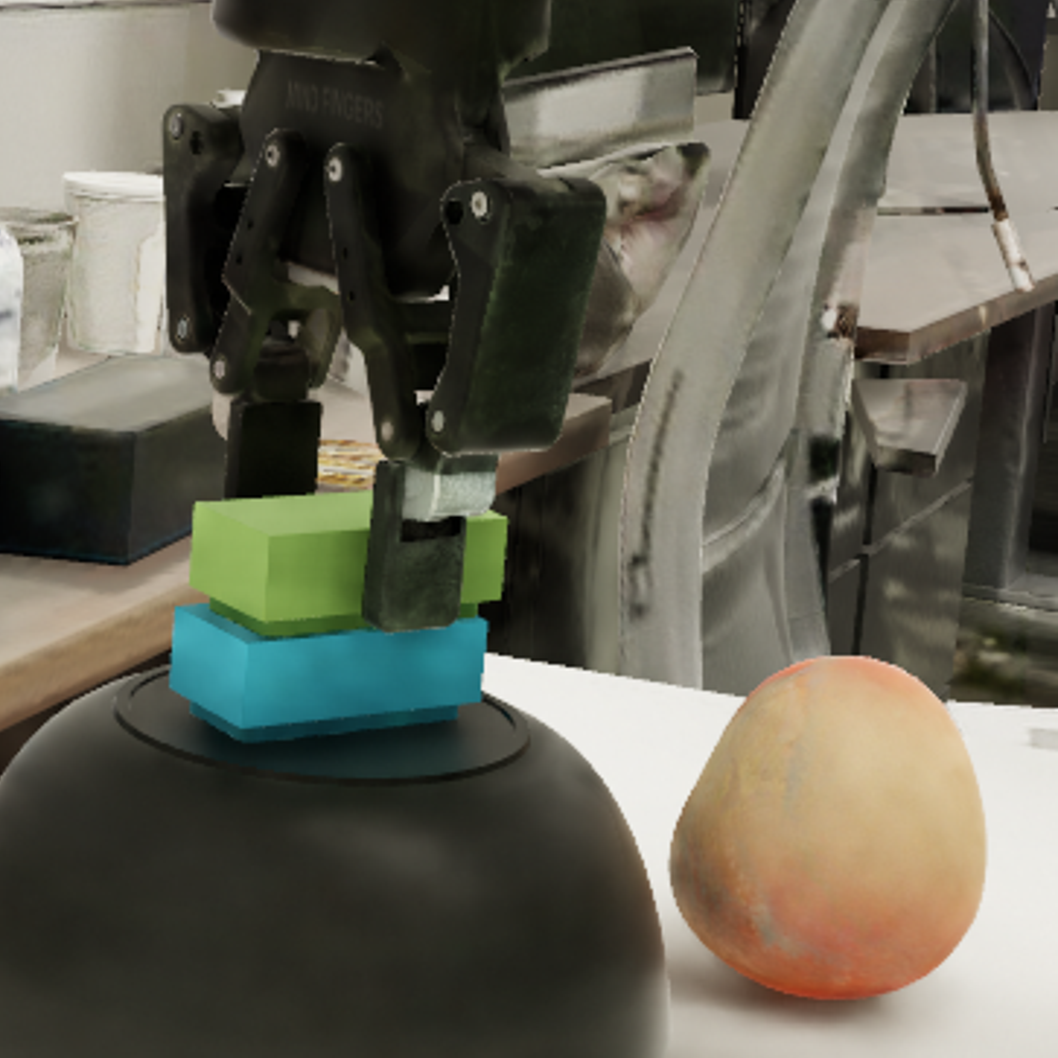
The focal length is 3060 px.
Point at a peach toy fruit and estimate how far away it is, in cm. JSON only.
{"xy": [849, 893], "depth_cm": 70.2}
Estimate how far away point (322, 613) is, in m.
0.668
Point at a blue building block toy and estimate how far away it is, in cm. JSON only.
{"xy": [249, 671], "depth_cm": 66.2}
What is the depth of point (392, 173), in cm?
64.8
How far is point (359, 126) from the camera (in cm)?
65.8
